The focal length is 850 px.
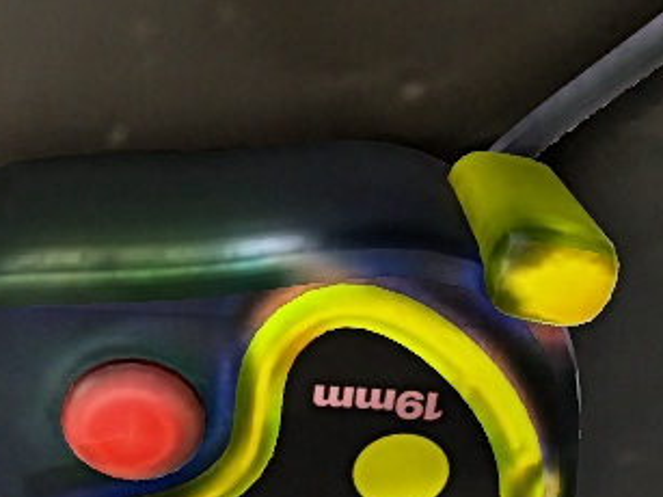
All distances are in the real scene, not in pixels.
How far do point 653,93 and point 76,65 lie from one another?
0.076 m

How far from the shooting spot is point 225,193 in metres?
0.096

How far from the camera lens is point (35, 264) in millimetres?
84

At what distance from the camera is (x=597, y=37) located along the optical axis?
4.31 inches

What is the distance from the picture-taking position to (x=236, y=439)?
0.091m

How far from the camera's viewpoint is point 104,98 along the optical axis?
109 mm

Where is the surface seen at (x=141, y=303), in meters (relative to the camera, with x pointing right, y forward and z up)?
(-0.019, 0.084, -0.005)

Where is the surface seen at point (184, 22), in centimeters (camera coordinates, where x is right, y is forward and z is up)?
(-1.9, 10.5, 2.9)

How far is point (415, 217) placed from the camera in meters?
0.089

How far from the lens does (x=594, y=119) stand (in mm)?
115

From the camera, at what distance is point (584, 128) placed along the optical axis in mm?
115

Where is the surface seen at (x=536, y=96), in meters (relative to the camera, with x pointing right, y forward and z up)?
(0.027, 0.113, 0.020)

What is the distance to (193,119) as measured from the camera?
11.1cm
